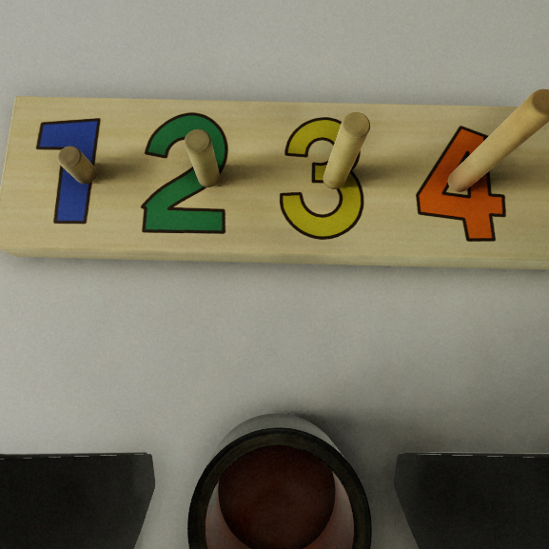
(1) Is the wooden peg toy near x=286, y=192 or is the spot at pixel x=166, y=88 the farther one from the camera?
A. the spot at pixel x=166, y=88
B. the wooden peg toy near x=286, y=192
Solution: A. the spot at pixel x=166, y=88
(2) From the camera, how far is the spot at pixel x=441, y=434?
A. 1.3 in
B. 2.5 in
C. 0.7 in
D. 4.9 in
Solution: D. 4.9 in
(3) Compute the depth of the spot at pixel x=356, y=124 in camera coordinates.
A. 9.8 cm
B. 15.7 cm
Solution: A. 9.8 cm
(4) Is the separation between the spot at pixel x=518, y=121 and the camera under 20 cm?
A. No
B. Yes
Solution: B. Yes
